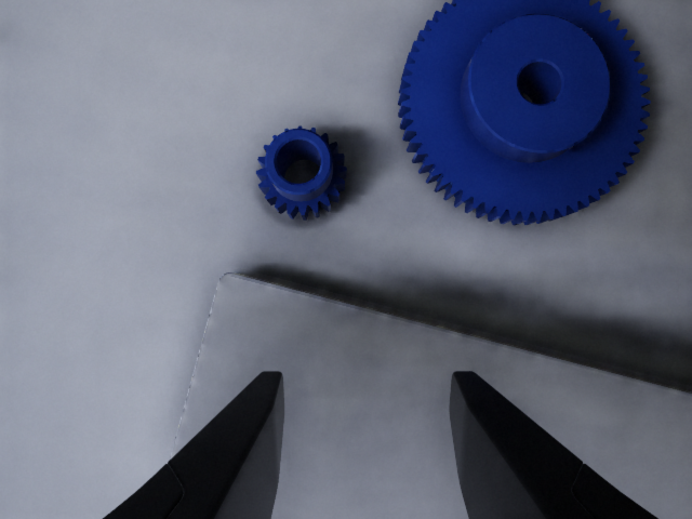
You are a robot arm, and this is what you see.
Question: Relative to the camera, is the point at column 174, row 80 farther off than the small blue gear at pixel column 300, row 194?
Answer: Yes.

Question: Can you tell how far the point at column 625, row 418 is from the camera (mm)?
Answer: Approximately 142 mm.

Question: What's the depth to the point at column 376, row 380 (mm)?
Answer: Approximately 142 mm.

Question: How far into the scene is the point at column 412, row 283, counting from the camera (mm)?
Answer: Approximately 157 mm.

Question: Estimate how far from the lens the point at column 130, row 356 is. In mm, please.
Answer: Approximately 155 mm.

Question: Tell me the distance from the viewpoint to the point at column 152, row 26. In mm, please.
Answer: Approximately 160 mm.

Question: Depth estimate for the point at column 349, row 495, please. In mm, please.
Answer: Approximately 140 mm.

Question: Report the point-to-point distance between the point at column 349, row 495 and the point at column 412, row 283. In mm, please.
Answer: Approximately 54 mm.

